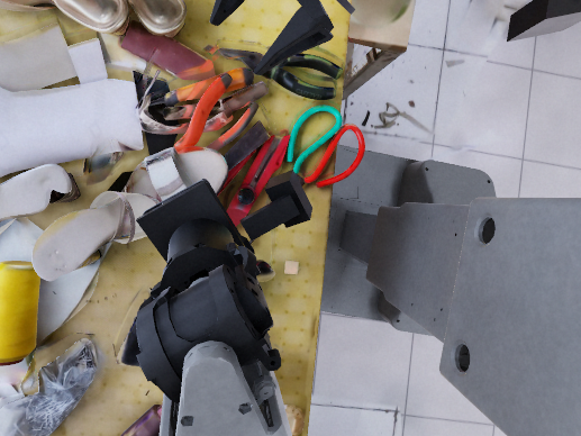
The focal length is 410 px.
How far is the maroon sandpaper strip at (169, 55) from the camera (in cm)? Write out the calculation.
Real span ≈ 4.5 cm
Edges: (163, 69), (177, 40)
Apparent span = √((177 - 163)² + (69 - 40)²) = 32 px
Distance from the camera = focal length · real span / apparent span = 410 · 4.5 / 32 = 57.7 cm
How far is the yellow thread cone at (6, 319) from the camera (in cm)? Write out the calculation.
Real span ≈ 13.3 cm
Edges: (2, 366), (12, 260)
Apparent span = √((12 - 2)² + (366 - 260)²) = 106 px
Distance from the camera = focal length · real span / apparent span = 410 · 13.3 / 106 = 51.4 cm
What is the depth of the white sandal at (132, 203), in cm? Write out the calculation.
Real span ≈ 27.3 cm
Edges: (32, 262), (220, 153)
Apparent span = √((220 - 32)² + (262 - 153)²) = 217 px
Distance from the camera = focal length · real span / apparent span = 410 · 27.3 / 217 = 51.6 cm
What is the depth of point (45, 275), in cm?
51.6
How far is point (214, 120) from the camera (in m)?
0.566
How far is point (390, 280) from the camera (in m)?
0.736
